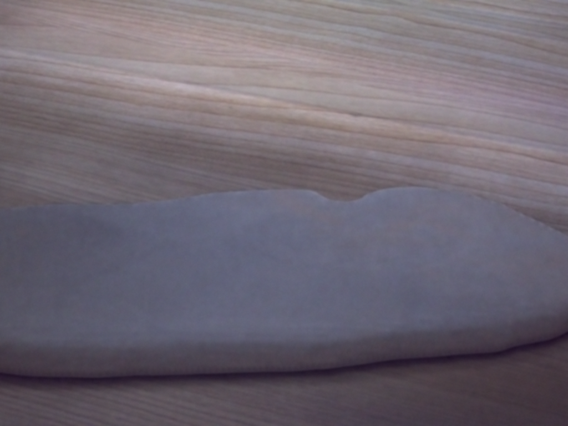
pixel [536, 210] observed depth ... 21.0 inches
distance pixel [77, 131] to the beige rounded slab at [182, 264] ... 4.3 inches
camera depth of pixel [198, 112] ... 22.9 inches
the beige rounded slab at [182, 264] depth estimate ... 18.4 inches
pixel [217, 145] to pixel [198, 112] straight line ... 1.0 inches
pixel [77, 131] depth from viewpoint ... 22.1 inches
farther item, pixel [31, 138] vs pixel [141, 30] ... Pixel [141, 30]
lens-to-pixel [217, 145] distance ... 22.1 inches
